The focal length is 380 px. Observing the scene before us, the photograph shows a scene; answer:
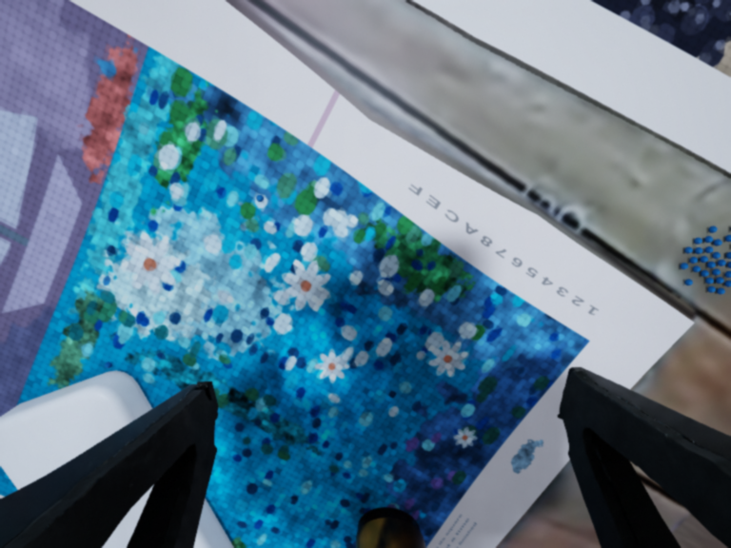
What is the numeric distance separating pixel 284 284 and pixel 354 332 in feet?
0.110

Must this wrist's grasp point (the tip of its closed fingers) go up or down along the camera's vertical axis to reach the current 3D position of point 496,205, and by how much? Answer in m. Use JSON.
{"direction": "up", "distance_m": 0.055}

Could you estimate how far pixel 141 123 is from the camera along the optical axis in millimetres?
133

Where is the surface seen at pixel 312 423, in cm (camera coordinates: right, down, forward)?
(-2.3, 6.4, 16.3)

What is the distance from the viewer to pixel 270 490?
17.2 cm

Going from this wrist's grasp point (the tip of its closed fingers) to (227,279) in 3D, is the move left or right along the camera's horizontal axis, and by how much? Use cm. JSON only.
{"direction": "left", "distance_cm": 5.8}

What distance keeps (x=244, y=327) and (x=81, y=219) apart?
72 millimetres

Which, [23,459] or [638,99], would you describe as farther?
[23,459]

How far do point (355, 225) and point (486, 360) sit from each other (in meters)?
0.076

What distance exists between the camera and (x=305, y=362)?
15.5 centimetres

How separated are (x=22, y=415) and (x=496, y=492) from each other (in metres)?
0.195

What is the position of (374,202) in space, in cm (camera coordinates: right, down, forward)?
(0.3, -2.6, 13.9)

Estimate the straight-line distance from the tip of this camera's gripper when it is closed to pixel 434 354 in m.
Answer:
0.063

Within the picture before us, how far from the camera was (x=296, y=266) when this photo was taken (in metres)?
0.145

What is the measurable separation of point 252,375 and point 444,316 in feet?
0.269

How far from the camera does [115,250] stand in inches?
5.69

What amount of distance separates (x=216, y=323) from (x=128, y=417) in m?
0.048

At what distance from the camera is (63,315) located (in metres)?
0.151

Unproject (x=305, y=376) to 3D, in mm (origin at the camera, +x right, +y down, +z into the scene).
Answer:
(-25, 42, 157)

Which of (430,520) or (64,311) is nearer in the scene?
(64,311)

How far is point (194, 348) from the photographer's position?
154 millimetres

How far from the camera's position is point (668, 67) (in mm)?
127

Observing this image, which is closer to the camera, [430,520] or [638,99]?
[638,99]

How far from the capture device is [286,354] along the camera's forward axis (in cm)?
15.5

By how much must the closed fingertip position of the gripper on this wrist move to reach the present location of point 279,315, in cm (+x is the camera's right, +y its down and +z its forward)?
(-3.9, -1.4, 5.5)
